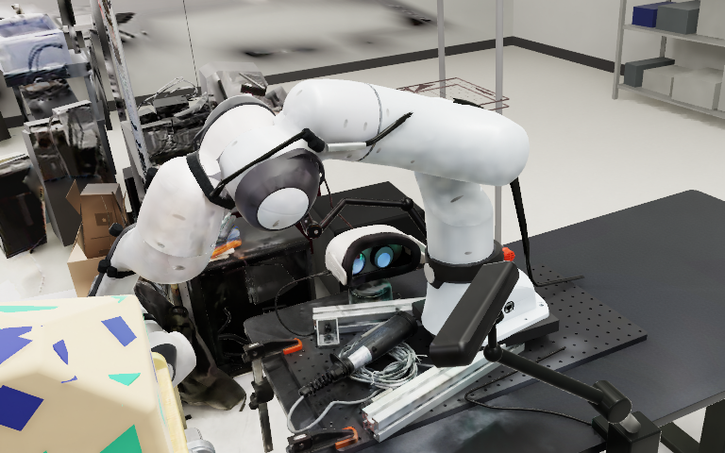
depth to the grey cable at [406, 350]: 116 centimetres
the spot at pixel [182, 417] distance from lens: 150 centimetres
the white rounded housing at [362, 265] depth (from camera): 134 centimetres
